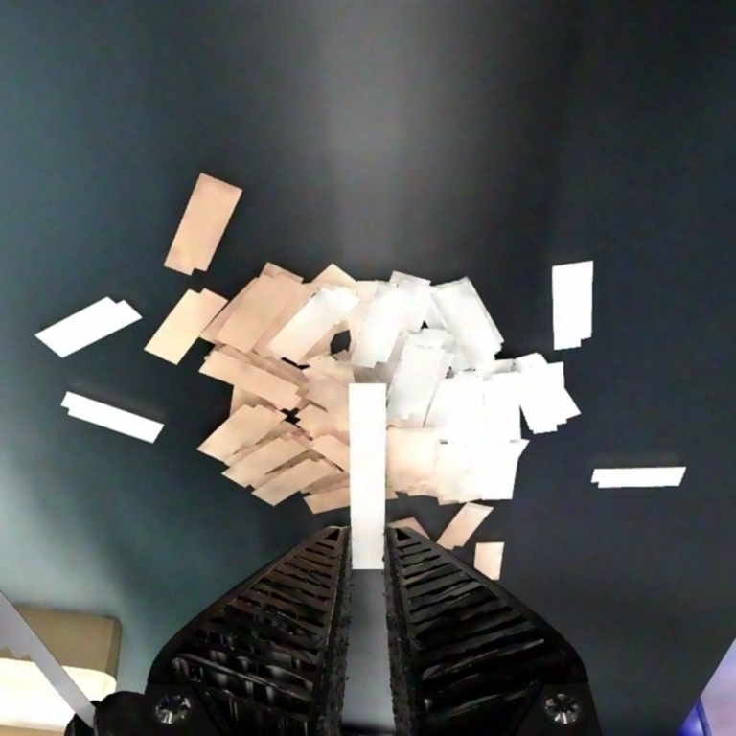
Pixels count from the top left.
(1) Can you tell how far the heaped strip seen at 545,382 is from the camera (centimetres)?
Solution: 17 cm.
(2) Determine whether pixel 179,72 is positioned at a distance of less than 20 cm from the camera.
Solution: Yes.
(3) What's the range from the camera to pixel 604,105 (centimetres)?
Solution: 13 cm.
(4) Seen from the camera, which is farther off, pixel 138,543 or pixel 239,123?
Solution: Pixel 138,543.
